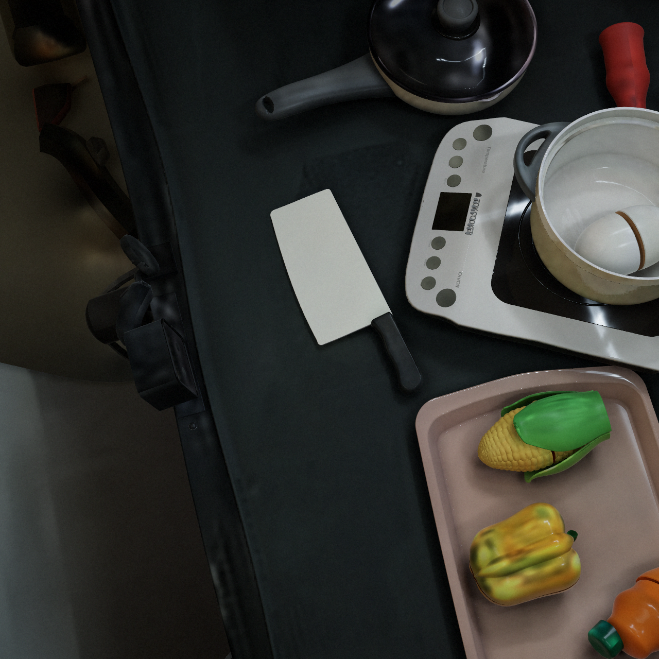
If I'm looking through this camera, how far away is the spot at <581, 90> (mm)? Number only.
748
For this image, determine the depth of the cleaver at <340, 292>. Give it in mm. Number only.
684
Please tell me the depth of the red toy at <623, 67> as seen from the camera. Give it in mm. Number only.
722
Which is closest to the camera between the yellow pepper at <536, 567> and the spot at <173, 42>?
yellow pepper at <536, 567>
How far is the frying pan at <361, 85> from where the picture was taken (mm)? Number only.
715
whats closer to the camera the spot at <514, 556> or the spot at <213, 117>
spot at <514, 556>
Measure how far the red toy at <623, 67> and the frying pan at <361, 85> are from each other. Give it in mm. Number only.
183
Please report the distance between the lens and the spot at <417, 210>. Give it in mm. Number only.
712
